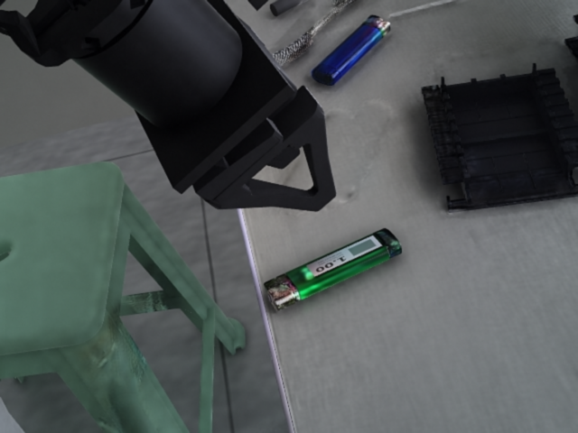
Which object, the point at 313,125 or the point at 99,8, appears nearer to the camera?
the point at 99,8

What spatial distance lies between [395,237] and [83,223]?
1.848 ft

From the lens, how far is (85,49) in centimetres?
30.5

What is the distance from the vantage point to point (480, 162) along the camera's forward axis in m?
0.529

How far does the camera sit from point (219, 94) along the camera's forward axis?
0.342 meters

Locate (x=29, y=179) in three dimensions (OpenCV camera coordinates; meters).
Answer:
(-0.336, -0.047, 1.027)

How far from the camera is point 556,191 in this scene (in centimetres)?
50.0

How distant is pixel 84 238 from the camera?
3.060 feet

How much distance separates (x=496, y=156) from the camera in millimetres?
530

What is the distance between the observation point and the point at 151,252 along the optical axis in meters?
1.080

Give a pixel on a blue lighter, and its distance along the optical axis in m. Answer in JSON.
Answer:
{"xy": [366, 32], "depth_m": 0.640}

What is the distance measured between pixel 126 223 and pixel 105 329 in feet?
0.618

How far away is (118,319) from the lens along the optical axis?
92.4cm

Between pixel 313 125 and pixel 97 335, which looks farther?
pixel 97 335

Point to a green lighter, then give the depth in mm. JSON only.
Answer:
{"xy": [312, 280], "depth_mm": 470}

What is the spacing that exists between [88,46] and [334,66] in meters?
0.334

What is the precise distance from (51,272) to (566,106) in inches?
23.70

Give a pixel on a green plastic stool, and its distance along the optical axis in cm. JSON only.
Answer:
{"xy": [45, 308], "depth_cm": 86.5}

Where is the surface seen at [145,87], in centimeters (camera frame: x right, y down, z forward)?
(-5.9, -5.3, 32.7)
